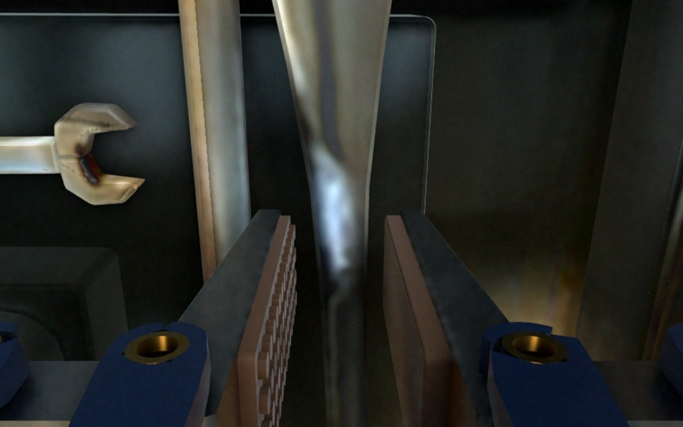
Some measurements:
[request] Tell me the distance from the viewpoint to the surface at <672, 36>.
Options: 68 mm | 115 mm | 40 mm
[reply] 115 mm
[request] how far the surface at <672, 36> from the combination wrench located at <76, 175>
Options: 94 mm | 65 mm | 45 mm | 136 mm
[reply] 136 mm
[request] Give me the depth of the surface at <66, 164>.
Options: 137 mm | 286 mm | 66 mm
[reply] 137 mm
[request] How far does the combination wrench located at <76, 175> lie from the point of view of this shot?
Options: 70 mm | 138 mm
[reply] 138 mm
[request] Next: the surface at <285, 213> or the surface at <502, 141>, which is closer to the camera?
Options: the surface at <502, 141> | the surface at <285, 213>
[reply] the surface at <285, 213>
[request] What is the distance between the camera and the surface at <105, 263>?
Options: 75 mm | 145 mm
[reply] 145 mm
